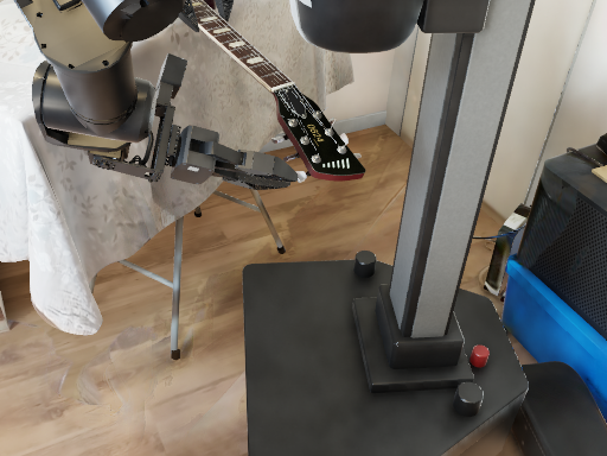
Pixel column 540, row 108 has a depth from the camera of 6.3 feet.
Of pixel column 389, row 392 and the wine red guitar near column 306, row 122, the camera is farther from pixel column 389, row 392.
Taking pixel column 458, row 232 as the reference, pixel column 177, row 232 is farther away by 1.5 feet.
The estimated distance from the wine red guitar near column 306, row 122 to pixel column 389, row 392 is 2.1 feet.
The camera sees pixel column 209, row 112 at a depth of 4.6 feet.
